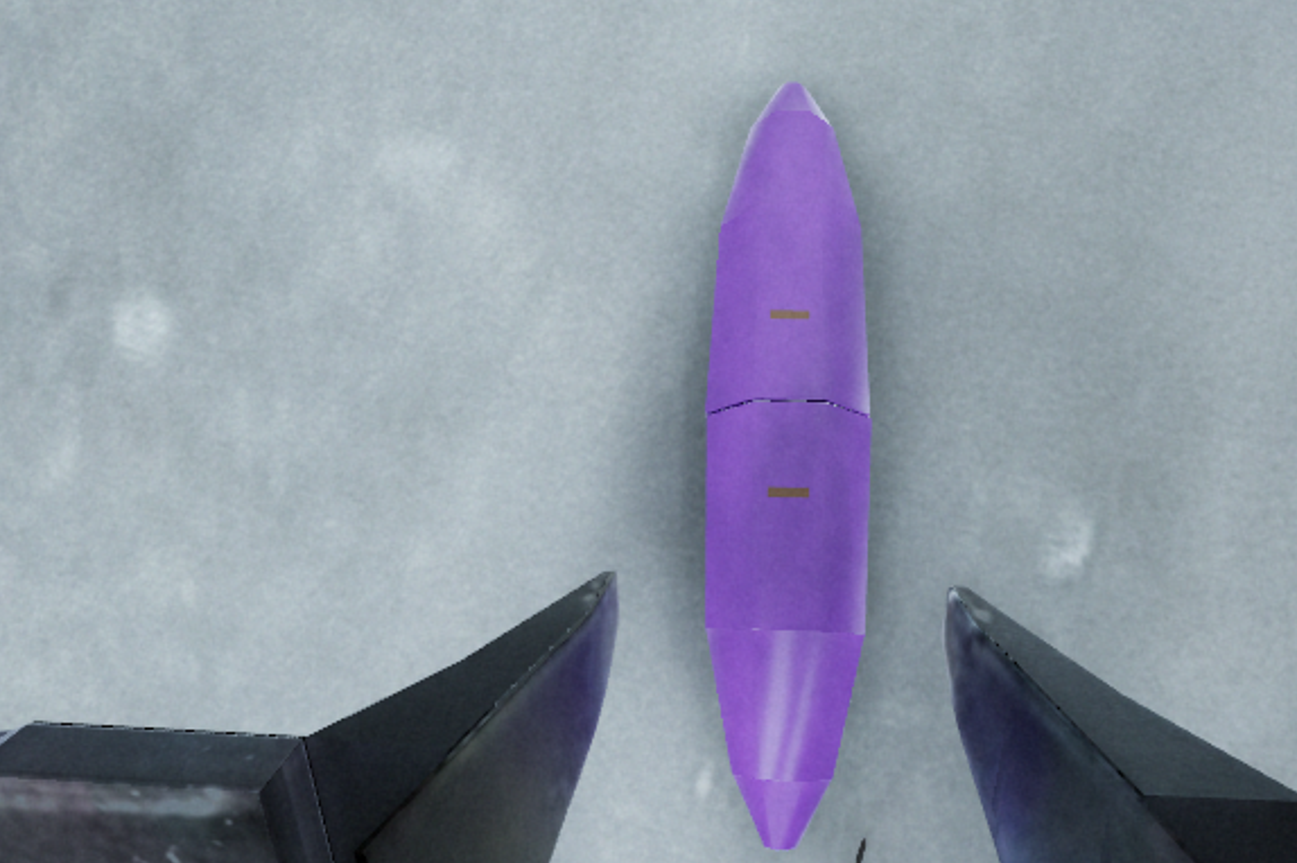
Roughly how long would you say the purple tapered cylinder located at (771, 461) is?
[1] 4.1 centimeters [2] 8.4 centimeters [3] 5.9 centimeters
[2]
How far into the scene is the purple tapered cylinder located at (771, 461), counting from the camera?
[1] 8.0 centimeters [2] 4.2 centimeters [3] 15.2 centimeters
[3]
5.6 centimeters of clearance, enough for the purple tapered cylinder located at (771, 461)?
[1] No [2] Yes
[2]
